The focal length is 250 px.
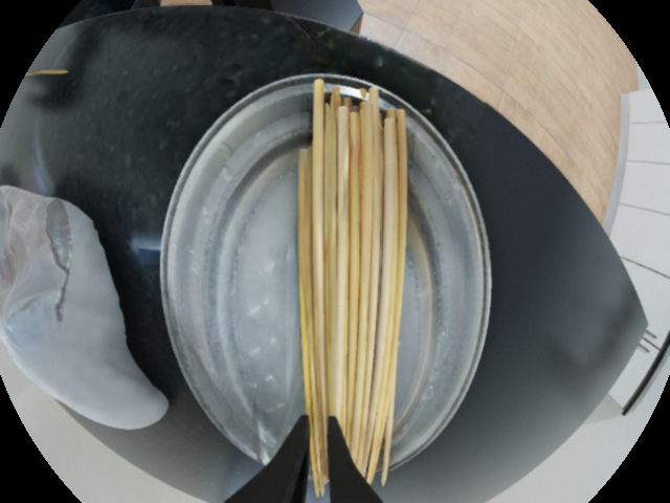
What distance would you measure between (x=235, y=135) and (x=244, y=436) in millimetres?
221

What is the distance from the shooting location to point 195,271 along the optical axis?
122 millimetres

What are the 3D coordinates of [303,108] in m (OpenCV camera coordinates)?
(-0.015, -0.066, 0.100)

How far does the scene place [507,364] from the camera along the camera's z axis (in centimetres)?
16.2

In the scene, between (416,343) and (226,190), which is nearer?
(226,190)

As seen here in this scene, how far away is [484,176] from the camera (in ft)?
0.404

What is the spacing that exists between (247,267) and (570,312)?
0.910ft

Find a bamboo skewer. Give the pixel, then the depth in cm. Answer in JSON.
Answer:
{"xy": [387, 253], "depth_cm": 10.7}

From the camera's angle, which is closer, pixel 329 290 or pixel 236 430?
pixel 329 290

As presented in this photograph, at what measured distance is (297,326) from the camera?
0.144m

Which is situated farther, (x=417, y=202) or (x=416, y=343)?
(x=416, y=343)

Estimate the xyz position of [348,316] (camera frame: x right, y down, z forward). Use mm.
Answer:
(7, 33, 120)

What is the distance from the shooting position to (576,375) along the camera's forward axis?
181 millimetres

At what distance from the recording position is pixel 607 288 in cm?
14.8

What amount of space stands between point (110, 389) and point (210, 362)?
0.280ft

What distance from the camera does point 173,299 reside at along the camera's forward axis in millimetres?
119

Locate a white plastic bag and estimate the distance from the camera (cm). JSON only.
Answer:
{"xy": [99, 375], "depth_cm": 9.4}

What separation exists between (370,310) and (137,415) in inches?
7.98

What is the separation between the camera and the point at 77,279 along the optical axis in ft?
0.301
